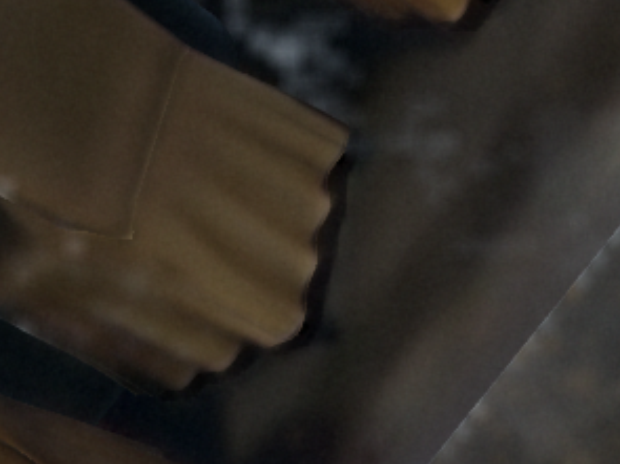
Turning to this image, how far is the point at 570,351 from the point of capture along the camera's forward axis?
1.649ft

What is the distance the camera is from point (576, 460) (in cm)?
47.8

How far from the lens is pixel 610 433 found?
47.3 cm

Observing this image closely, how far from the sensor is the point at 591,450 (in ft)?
1.559

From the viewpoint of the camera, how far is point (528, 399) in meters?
0.507
